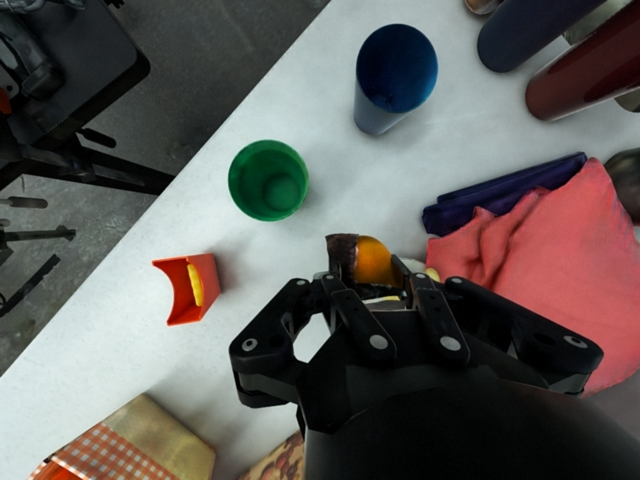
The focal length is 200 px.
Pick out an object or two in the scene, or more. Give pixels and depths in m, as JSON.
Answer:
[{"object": "dark red tumbler", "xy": [558, 92], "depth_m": 0.235}, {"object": "blue cup", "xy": [392, 89], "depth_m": 0.246}, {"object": "green cup", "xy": [272, 174], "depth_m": 0.264}]

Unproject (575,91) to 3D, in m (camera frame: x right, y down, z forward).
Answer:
(0.290, -0.168, 0.224)

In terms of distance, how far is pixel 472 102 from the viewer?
27.0 cm

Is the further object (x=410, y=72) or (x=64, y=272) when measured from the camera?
(x=64, y=272)

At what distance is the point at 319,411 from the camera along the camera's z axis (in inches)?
2.22

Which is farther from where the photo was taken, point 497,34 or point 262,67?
point 262,67

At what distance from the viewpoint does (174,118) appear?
1.070 meters

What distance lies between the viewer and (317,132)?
10.51 inches

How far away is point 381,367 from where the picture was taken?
6.6 cm

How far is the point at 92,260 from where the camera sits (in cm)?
112.7

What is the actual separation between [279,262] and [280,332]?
204 mm

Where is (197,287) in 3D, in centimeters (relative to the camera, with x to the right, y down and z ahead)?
(-14.6, 5.7, 23.6)

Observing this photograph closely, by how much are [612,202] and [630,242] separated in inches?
2.80

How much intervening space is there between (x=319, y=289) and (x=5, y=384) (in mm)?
512

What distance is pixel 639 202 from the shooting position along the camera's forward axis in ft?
0.818

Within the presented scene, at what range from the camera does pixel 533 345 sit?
73mm

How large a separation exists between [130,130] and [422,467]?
1602mm

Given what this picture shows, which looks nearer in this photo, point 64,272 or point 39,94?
point 39,94
